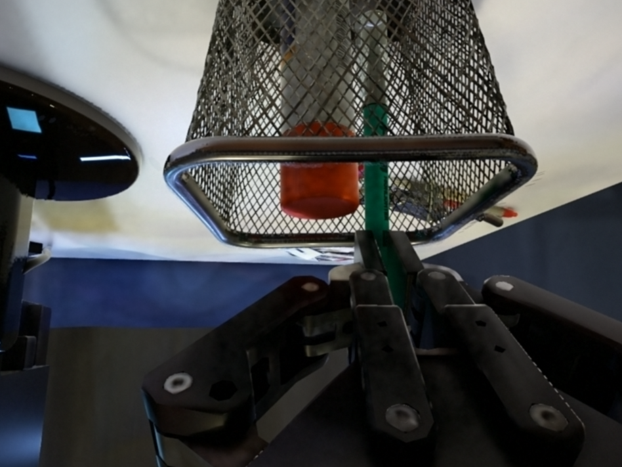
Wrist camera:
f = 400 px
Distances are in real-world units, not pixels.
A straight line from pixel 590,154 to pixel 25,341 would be 0.533 m long.
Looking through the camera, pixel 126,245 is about 0.644 m away.
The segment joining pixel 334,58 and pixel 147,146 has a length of 0.230 m.
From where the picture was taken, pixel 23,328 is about 0.410 m away.
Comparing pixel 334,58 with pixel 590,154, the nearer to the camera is pixel 334,58.
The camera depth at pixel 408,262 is 0.138 m.
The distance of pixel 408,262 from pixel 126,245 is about 0.604 m.
